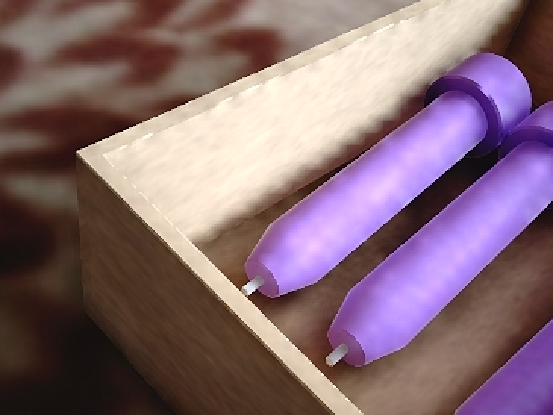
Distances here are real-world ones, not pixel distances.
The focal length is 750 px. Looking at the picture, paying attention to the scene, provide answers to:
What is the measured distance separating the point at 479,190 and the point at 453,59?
48 mm

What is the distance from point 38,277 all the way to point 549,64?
0.502 feet

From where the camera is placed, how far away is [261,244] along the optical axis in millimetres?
156

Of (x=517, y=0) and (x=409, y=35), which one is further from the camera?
(x=517, y=0)

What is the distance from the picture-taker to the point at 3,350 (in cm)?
14.9

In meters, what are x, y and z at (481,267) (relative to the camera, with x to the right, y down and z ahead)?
(0.045, 0.013, 0.163)

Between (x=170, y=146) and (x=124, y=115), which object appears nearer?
(x=170, y=146)

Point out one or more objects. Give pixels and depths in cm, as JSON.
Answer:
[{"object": "purple cylinder", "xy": [494, 100], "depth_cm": 18.6}]

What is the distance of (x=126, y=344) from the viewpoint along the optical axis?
147 mm

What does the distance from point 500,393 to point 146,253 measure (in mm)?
70

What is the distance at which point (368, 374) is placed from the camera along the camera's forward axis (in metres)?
0.153

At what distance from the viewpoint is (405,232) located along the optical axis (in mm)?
182

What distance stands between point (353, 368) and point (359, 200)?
36 millimetres

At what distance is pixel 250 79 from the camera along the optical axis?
0.144m

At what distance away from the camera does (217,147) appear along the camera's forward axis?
0.147 metres

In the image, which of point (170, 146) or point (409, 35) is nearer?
point (170, 146)

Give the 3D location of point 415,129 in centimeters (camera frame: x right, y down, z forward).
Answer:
(3.4, -1.9, 18.0)

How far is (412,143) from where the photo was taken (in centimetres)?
17.6
